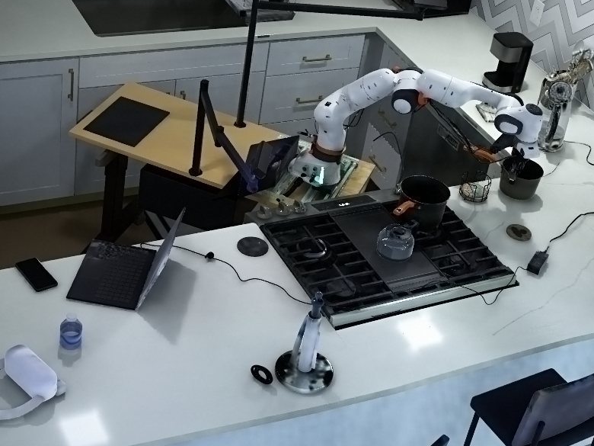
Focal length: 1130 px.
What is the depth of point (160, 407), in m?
3.26
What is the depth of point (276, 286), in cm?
381.1
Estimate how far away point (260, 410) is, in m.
3.33
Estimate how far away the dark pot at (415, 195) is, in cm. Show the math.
Actual span ≈ 17.6 cm
Edges: (399, 194), (444, 210)
Span in the image = √((444 - 399)² + (210 - 194)²) = 48 px
Depth = focal length · actual span / span in the image = 1130 · 17.6 / 48 = 414.3 cm
